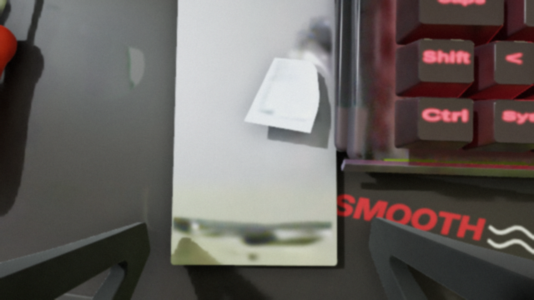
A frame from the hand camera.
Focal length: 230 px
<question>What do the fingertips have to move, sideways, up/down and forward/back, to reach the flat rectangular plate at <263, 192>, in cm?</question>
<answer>It needs 0.2 centimeters to the right, 1.1 centimeters up and 1.5 centimeters forward.</answer>
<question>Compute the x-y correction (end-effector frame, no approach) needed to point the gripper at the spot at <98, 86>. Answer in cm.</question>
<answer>Correction is 8.1 centimeters to the left and 5.7 centimeters up.</answer>
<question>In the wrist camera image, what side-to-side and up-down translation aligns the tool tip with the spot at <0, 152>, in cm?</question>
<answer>Roughly 12.8 centimeters to the left and 2.5 centimeters up.</answer>
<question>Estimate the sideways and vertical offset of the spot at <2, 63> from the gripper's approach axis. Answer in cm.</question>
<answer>The sideways and vertical offset from the gripper's axis to the spot at <2, 63> is 12.2 centimeters to the left and 6.7 centimeters up.</answer>
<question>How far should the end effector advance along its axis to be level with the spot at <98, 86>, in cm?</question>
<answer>Close to 3.9 centimeters.</answer>
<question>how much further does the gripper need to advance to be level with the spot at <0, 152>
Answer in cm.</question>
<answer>Still 2.9 centimeters.</answer>
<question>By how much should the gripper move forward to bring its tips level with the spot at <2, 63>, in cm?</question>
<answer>3.7 centimeters from the fingertips.</answer>
